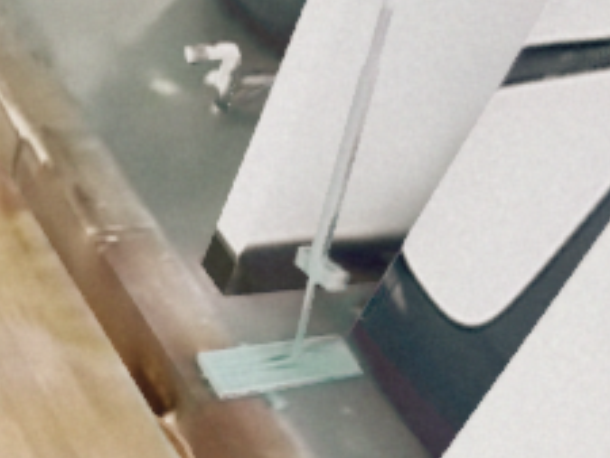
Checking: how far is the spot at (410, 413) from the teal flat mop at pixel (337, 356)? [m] 0.2
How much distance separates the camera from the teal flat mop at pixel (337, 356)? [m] 2.1
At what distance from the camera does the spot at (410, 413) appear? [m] 1.9
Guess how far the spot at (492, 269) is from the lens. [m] 1.8
